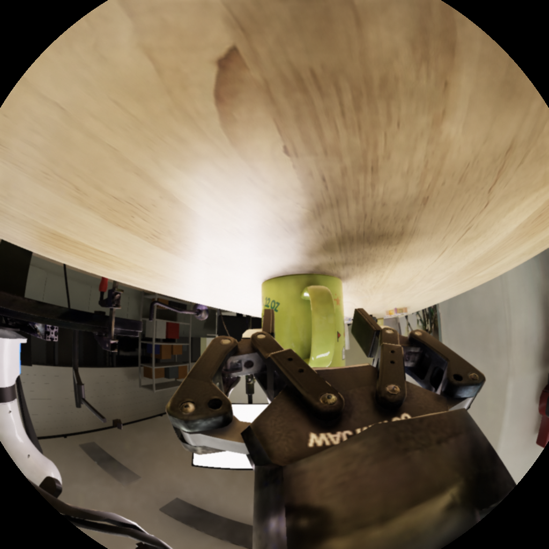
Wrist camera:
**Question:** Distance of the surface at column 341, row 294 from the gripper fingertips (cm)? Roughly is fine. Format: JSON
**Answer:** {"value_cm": 6}

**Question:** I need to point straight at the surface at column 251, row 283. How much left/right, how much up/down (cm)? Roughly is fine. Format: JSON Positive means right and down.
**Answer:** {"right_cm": -5, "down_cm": -1}

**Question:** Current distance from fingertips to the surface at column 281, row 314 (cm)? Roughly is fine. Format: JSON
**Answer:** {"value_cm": 3}

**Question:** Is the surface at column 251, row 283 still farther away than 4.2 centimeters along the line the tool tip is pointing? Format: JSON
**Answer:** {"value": true}

